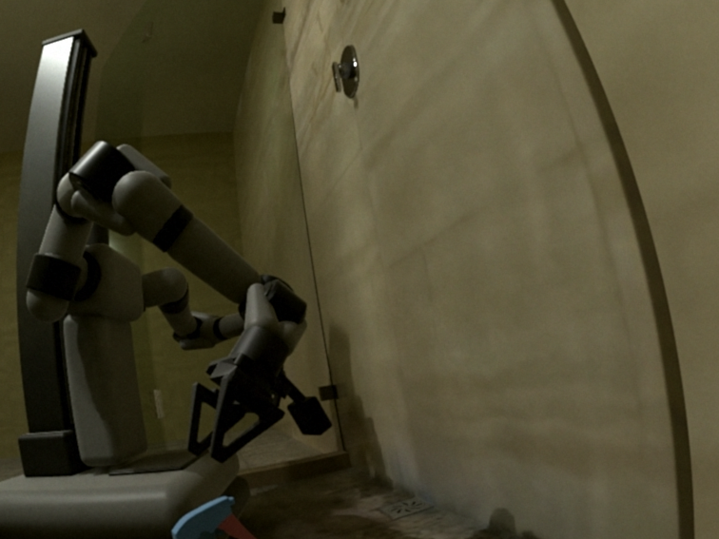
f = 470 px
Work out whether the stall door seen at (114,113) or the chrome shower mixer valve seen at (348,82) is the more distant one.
the stall door

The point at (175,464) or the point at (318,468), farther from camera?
the point at (318,468)

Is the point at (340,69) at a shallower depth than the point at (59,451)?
no

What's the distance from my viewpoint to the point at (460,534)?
approx. 687 mm

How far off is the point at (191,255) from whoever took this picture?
approx. 548 mm

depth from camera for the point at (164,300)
approx. 1014 mm

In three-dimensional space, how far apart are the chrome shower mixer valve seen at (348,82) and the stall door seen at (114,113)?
approx. 1224 mm

